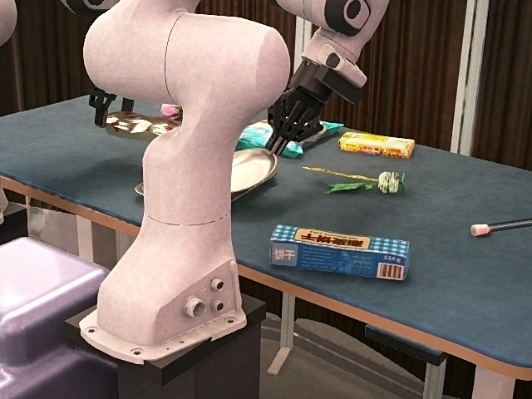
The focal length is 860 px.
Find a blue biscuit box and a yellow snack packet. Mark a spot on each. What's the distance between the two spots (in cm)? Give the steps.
Blue biscuit box: pixel (348, 253), depth ≈ 126.3 cm
Yellow snack packet: pixel (357, 140), depth ≈ 180.0 cm
Gap across the image ≈ 21.4 cm
Depth gap = 180.0 - 126.3 = 53.7 cm
Straight-line distance = √(gap across the image² + depth gap²) = √(21.4² + 53.7²) = 57.8 cm
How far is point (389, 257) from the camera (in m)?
1.251
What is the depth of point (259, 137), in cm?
177.2
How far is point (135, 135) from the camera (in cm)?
161.9
